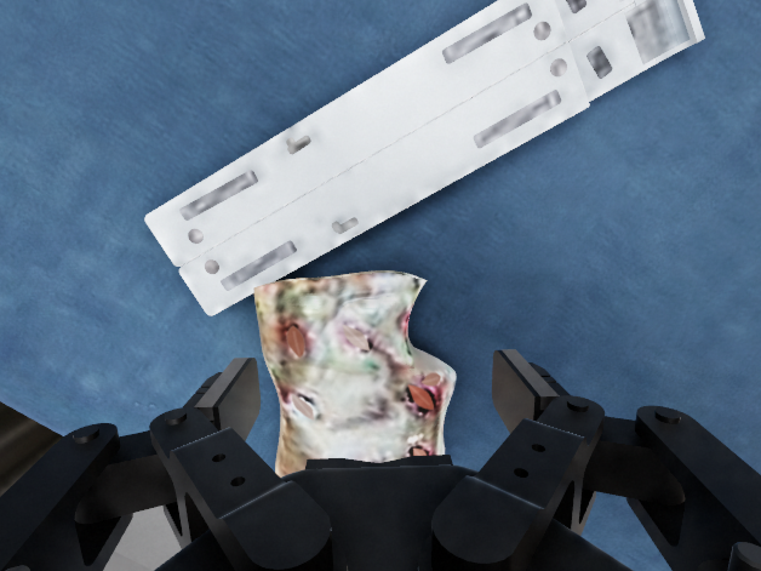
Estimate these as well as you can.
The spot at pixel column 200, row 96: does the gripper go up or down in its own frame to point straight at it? You'd move up.
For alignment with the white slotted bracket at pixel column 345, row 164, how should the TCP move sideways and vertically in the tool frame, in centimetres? That's 1.3 centimeters left and 7.9 centimeters up.
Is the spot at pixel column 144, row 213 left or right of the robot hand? Left, judging by the image.
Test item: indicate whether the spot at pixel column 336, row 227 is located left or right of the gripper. The answer is left.
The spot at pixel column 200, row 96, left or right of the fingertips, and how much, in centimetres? 8.6 centimeters left.
